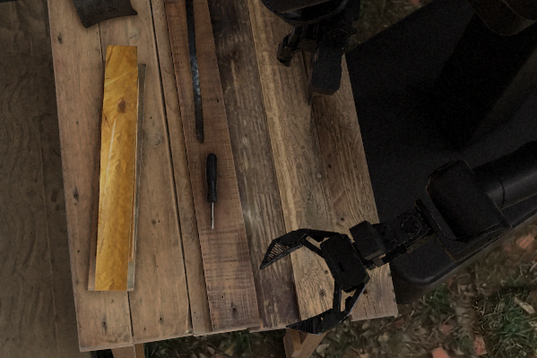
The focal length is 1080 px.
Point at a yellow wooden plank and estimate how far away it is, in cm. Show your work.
Position in the image: (125, 66)
Opposite edges: (110, 290), (123, 45)
Size in pixels = sqrt((123 - 110)^2 + (290 - 45)^2) = 245 px
Actual size ≈ 43.6 cm
Distance = focal length * actual size / size in pixels = 1080 * 43.6 / 245 = 192.2 cm
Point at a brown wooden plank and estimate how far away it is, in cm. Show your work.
Position in the image: (222, 250)
Opposite edges: (180, 112), (225, 106)
Size in pixels = sqrt((225 - 180)^2 + (112 - 106)^2) = 45 px
Actual size ≈ 8.1 cm
Distance = focal length * actual size / size in pixels = 1080 * 8.1 / 45 = 194.4 cm
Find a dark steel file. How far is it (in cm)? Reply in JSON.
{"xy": [200, 137], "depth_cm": 190.0}
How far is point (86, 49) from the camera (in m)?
1.987
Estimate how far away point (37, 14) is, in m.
2.887
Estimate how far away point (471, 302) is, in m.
2.750
